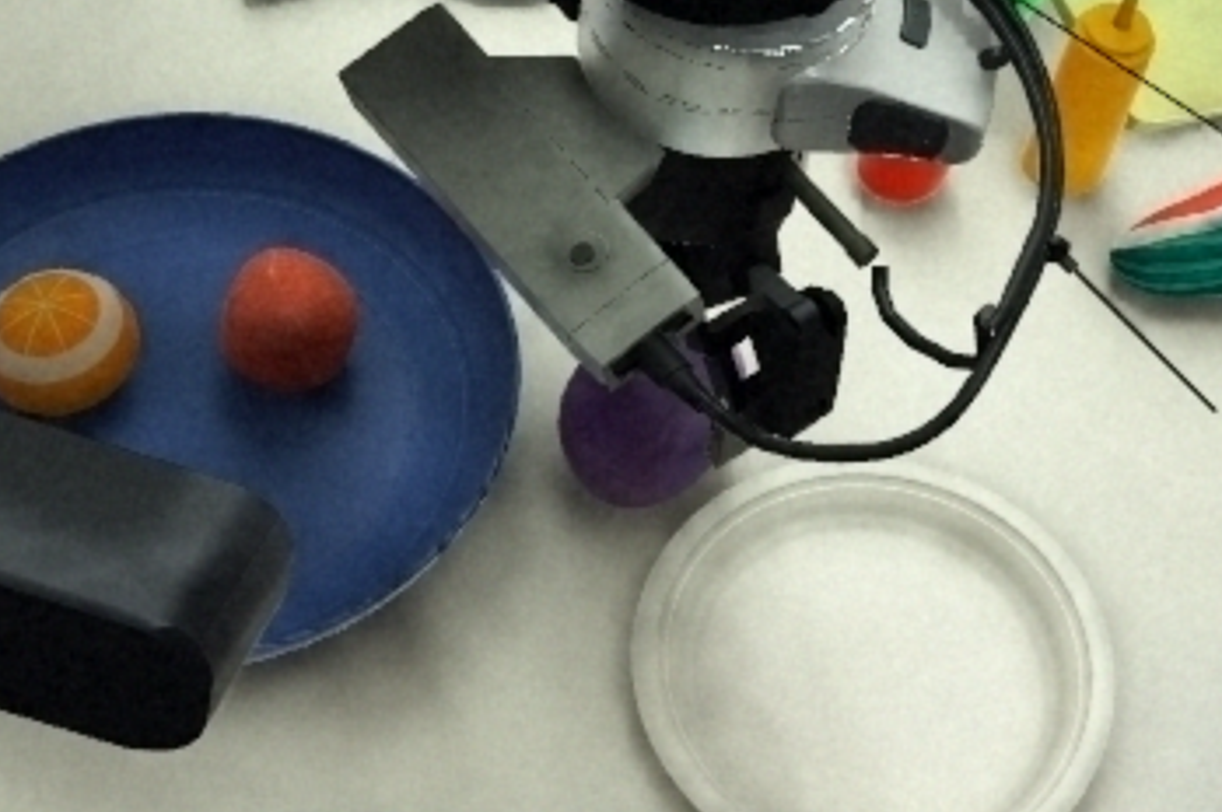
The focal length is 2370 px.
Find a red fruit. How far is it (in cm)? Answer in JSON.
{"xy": [288, 292], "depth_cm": 88.2}
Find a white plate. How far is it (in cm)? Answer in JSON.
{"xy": [849, 614], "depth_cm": 89.3}
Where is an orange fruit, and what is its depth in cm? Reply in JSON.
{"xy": [50, 344], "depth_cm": 86.9}
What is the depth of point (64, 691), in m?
0.373
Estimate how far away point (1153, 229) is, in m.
0.991
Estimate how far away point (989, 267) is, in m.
1.009
